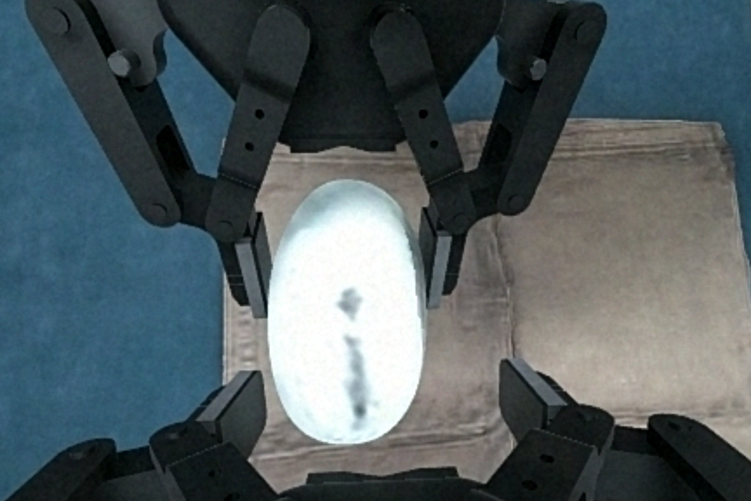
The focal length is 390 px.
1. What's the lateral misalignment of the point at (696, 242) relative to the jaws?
right 26 centimetres
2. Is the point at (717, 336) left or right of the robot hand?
right
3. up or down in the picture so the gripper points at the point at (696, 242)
up
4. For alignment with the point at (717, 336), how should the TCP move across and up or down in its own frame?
right 27 centimetres, then down 3 centimetres
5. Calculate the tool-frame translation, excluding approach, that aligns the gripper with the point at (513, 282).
right 11 centimetres, then up 1 centimetre
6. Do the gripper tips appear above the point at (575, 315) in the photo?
no
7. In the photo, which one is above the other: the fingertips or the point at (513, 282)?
the point at (513, 282)
